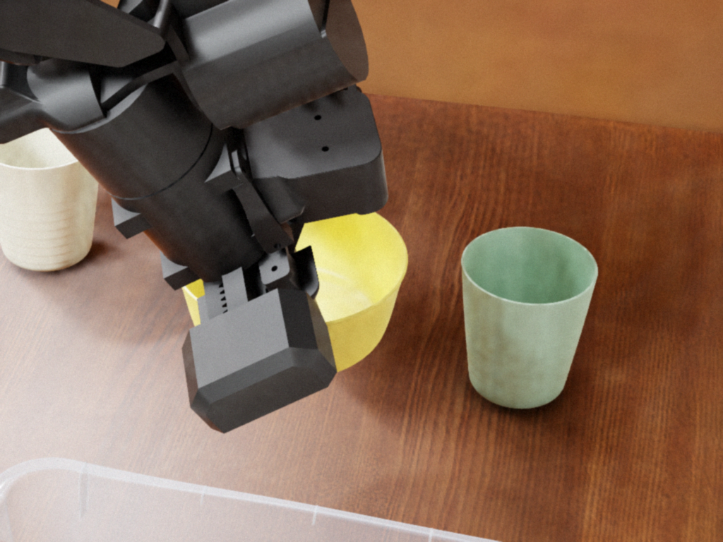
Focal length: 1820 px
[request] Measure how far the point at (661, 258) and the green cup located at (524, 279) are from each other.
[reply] 6.0 inches
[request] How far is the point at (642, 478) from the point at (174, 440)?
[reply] 10.2 inches
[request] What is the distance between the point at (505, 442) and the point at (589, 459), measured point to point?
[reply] 1.9 inches
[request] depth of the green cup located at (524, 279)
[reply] 41.5 inches
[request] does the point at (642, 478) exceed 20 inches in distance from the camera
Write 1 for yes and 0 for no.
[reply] 1
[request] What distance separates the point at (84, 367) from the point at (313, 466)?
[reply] 6.2 inches
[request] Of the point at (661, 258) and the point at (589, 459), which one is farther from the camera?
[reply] The point at (661, 258)
